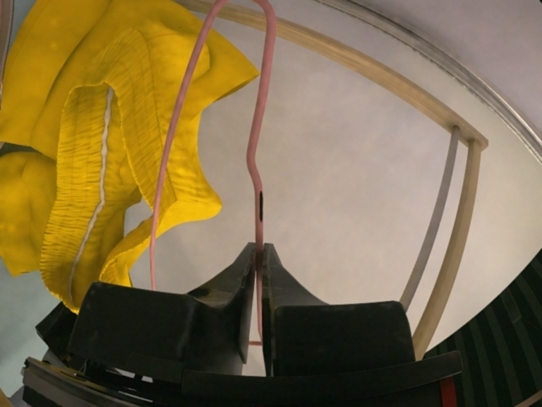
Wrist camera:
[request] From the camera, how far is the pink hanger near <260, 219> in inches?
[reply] 4.7 in.
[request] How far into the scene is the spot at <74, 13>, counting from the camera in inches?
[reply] 7.4 in.
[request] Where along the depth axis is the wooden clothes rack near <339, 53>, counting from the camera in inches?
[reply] 9.9 in.
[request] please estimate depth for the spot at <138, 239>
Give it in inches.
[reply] 10.1 in.
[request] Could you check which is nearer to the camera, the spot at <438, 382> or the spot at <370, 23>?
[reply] The spot at <438, 382>.
